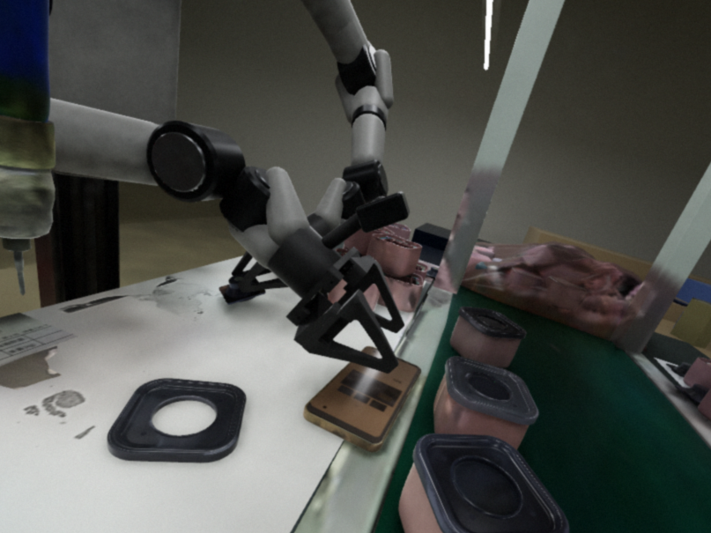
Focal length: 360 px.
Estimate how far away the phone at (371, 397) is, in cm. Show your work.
Physical span ≈ 8.1 cm
Edge pixels: (333, 377), (399, 413)
Apparent span = √((399 - 333)² + (413 - 377)²) = 75 px
Distance = focal length · physical span / apparent span = 360 · 8.1 / 75 = 38.9 cm
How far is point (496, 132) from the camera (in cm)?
74.3
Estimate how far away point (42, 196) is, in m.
0.196
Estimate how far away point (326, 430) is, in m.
0.325
